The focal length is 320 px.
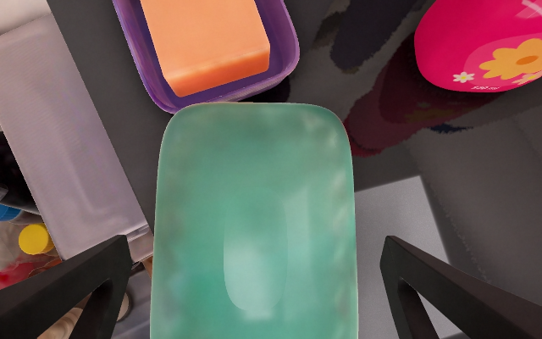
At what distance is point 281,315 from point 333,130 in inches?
2.66

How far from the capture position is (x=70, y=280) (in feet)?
0.258

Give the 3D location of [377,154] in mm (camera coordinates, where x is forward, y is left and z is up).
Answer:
(172, -57, 8)

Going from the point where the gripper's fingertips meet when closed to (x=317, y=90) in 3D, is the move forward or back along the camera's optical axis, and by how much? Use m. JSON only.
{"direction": "forward", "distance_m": 0.062}

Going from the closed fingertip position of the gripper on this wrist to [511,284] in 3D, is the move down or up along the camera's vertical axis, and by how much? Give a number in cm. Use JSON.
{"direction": "down", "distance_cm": 3.0}

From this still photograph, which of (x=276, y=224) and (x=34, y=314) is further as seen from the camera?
(x=276, y=224)

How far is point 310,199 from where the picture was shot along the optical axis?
11.3 cm

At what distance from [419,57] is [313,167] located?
0.104 meters

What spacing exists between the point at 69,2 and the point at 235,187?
6.11 inches

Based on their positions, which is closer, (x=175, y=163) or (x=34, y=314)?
(x=34, y=314)

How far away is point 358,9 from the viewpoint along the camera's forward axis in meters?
0.185

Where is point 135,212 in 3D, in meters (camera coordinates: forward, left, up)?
(0.203, 0.085, -0.027)

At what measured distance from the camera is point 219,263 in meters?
0.108

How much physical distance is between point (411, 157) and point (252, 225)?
106 millimetres

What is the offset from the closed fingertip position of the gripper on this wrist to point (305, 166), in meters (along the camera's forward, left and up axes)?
(0.001, -0.017, 0.029)

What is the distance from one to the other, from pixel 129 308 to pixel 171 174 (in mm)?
386

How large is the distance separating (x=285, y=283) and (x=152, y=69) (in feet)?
0.407

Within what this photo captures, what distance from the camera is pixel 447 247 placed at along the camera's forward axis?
166 millimetres

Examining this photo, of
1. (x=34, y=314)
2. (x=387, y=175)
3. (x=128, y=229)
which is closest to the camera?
(x=34, y=314)

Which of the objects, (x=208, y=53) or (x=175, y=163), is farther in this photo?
(x=208, y=53)

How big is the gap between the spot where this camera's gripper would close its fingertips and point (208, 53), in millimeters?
89

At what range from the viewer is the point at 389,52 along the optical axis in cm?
18.2

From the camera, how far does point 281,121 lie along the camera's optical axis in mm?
120

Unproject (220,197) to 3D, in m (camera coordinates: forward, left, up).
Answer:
(0.111, 0.017, -0.009)

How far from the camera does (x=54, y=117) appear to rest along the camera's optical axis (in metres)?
0.208

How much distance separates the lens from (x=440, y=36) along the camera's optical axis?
6.04 inches

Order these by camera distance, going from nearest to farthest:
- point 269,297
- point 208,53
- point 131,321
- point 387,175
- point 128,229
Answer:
1. point 269,297
2. point 208,53
3. point 387,175
4. point 128,229
5. point 131,321
